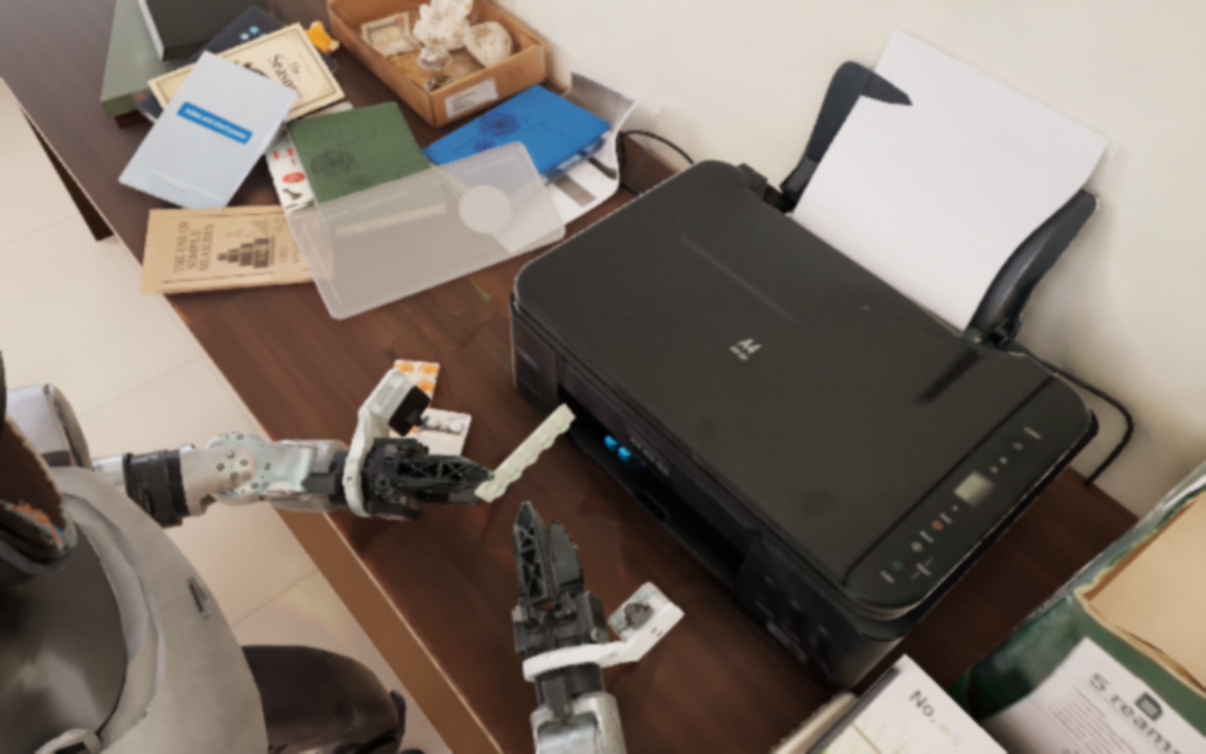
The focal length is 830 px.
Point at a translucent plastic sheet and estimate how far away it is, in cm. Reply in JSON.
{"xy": [501, 209], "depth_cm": 100.9}
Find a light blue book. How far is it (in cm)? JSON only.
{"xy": [198, 162], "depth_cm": 101.9}
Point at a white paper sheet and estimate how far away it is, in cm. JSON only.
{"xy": [928, 230], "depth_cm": 78.3}
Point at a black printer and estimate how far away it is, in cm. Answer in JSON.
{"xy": [713, 390], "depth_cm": 68.9}
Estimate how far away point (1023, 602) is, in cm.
76.8
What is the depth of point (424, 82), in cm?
119.5
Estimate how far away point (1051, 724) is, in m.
0.584
